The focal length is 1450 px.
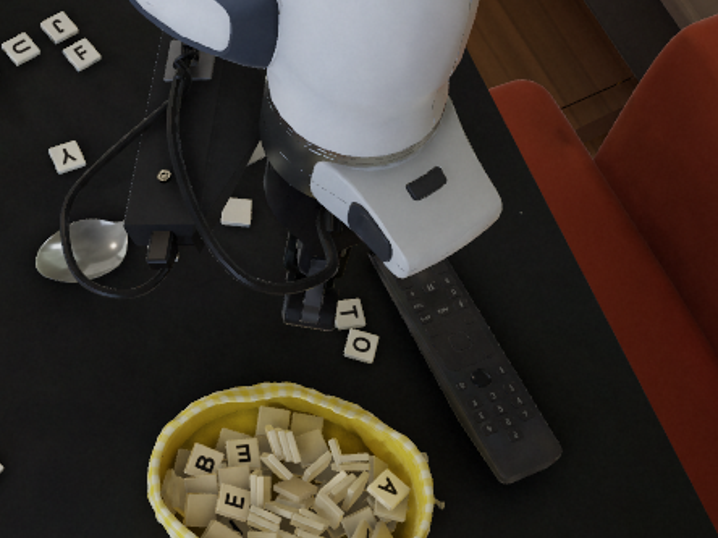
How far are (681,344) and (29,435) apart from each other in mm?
825

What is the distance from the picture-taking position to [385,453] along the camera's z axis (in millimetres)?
865

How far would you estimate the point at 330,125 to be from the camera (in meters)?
0.666

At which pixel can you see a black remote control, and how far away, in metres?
(461, 333), 0.901 metres

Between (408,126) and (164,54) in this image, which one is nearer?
(408,126)

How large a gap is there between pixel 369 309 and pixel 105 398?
17.6 centimetres

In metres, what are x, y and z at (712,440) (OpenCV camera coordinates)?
(0.348, 0.169, 1.438)

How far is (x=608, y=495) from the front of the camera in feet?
2.918

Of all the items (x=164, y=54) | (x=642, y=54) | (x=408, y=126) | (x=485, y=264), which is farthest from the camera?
(x=642, y=54)

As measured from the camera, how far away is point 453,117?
711 mm

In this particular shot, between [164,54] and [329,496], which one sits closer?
[164,54]

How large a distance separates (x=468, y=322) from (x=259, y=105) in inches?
9.23

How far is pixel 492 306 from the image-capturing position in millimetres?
939

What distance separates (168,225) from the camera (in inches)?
27.48

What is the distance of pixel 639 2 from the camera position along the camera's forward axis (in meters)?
1.915

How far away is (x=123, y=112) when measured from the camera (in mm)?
963

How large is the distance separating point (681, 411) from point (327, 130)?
872 mm

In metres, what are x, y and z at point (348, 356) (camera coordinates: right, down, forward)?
(-0.007, 0.054, 0.902)
